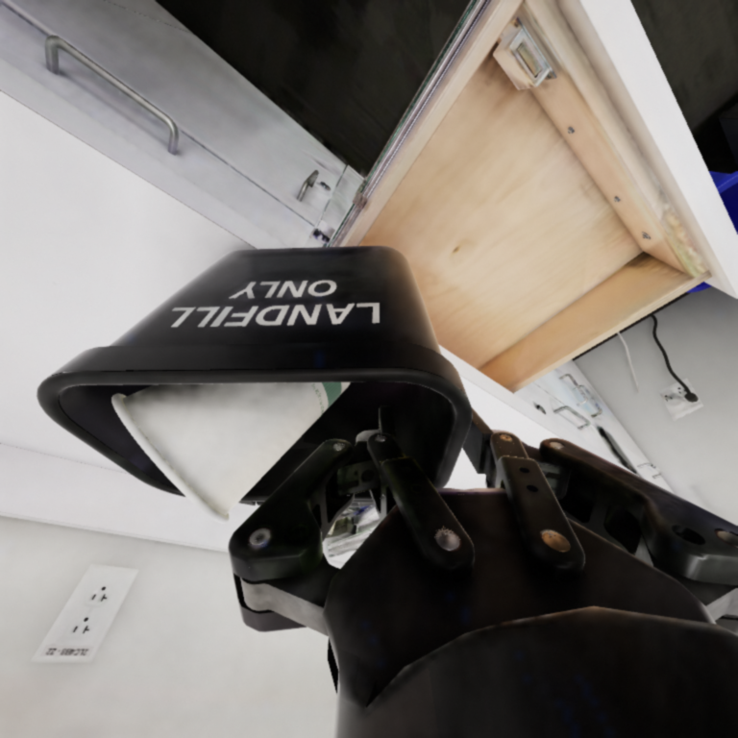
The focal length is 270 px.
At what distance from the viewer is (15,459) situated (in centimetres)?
47.7

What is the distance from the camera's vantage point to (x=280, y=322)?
0.435ft

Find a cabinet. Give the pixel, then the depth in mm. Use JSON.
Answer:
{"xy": [162, 14], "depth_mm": 575}

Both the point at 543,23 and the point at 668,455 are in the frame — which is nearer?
the point at 543,23

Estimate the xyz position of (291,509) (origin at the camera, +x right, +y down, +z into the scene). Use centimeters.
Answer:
(-2.3, 4.2, 8.0)

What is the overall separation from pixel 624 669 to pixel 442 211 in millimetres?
404

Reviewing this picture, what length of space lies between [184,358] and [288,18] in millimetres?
1042

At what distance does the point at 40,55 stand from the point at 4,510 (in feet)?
2.043

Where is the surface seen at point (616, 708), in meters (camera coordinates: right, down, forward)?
(0.023, 0.032, 0.026)

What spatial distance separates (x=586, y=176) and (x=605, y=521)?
0.400 metres

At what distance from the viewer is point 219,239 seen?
22.7cm

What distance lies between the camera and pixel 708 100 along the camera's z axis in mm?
755

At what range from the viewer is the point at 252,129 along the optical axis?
0.486 meters

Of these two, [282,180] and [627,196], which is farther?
[282,180]

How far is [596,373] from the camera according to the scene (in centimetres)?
117.3

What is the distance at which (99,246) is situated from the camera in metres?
0.233

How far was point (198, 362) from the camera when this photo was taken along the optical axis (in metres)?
0.105

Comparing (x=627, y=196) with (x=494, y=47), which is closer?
(x=494, y=47)
